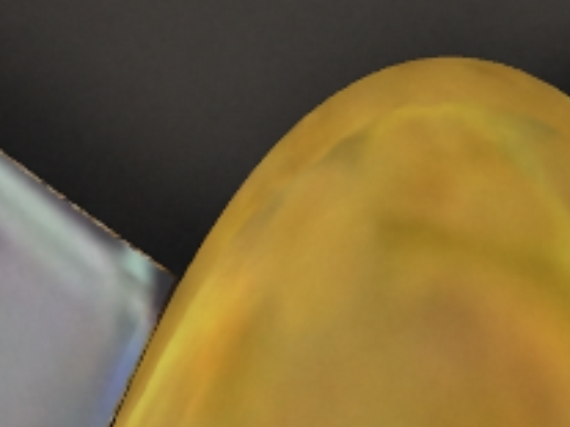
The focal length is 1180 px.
Is the camera more than 30 cm away from pixel (103, 194)? Write 1 for yes and 0 for no. Answer: 0
So how far away from us is pixel (185, 422) in this picture? Answer: I'd say 9.8 cm.
Does the gap between the lens and pixel (486, 323) exceed 6 cm? Write 1 for yes and 0 for no. Answer: 1
Next: depth of pixel (59, 205) minus depth of pixel (419, 362). Answer: Estimated 2.2 cm.
